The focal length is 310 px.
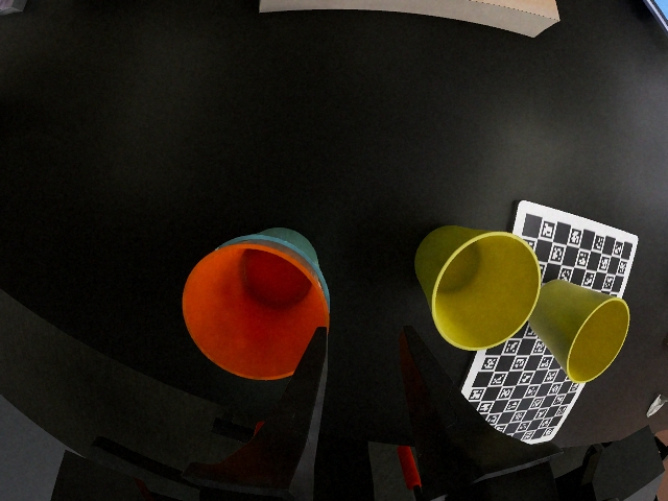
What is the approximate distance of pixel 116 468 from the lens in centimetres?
21.7

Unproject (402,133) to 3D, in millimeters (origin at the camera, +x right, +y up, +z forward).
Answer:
(53, 91, 225)

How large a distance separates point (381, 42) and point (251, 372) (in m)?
0.252

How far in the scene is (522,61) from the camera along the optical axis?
0.676 ft

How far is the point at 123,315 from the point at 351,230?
0.242m

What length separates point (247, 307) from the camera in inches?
8.49

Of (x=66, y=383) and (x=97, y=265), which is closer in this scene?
(x=97, y=265)

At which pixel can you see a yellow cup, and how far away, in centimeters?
(478, 308), 21.7 centimeters

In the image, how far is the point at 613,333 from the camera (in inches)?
7.59

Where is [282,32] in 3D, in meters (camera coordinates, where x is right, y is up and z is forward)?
(-0.041, 0.173, 0.203)

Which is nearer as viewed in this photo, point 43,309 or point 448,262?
point 448,262

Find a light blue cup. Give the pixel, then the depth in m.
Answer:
[314,264], 0.166 m

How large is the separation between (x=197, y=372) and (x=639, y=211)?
526 millimetres

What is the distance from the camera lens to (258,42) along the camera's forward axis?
0.671 ft

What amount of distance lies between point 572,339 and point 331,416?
0.779ft

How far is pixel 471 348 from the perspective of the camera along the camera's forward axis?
0.181 meters

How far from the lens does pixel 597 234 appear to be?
239 mm

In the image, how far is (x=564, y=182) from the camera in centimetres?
23.3
